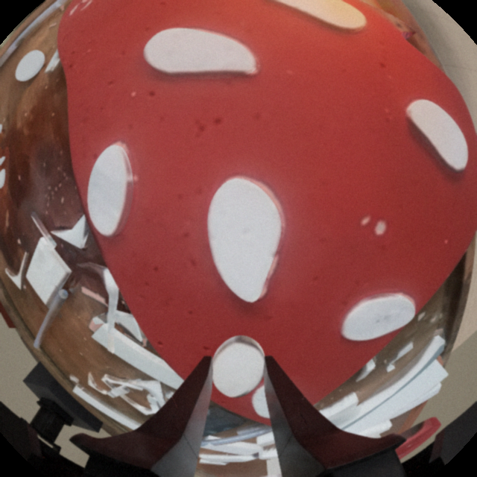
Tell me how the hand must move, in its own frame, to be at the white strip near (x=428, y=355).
right: 203 millimeters, down: 64 millimeters, forward: 17 millimeters
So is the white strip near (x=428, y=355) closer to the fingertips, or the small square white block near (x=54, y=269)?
the small square white block
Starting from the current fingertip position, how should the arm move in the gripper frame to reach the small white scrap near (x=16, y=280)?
left: 217 millimeters, up: 18 millimeters, forward: 28 millimeters
